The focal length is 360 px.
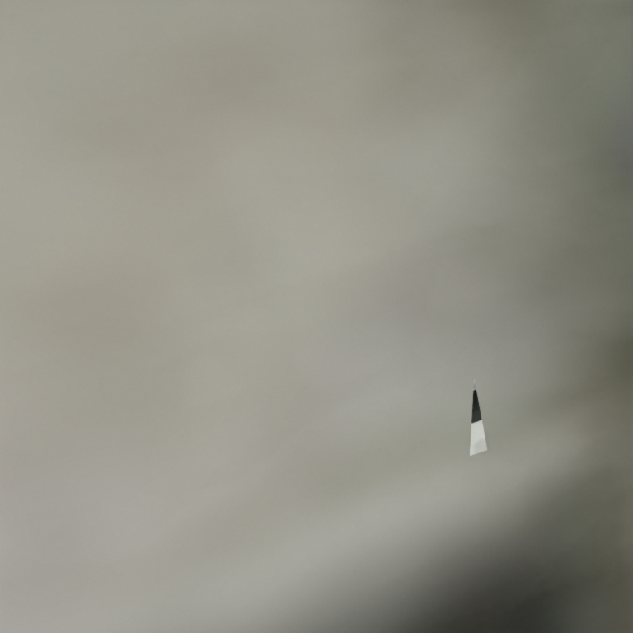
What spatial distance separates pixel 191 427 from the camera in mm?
332

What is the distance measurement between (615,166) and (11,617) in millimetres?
728

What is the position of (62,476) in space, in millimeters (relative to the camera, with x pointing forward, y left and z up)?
(315, 221, -139)

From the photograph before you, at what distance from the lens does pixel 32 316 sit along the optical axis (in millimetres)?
293

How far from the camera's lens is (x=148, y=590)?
346mm

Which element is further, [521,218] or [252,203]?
[521,218]

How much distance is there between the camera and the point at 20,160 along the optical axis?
0.28 metres

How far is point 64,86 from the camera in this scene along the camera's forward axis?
276 mm

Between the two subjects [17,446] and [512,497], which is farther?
[512,497]

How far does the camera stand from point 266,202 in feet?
1.04

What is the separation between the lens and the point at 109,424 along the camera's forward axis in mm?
317

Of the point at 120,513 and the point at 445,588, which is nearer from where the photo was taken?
the point at 120,513

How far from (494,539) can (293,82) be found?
1.713 ft

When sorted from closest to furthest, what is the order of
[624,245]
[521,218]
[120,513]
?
1. [120,513]
2. [521,218]
3. [624,245]

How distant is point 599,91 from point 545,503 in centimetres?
45.3

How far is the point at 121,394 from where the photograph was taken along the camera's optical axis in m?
0.32

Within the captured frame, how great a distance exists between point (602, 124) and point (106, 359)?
0.53m

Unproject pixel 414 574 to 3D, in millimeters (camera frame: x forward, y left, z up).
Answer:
(405, -110, -289)

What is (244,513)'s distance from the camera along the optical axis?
354mm

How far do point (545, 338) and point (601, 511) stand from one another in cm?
24.6

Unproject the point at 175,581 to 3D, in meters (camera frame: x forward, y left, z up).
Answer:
(0.350, 0.136, -0.256)

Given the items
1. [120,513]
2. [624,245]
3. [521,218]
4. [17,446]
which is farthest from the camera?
[624,245]

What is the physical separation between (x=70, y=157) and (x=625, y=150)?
0.53 m
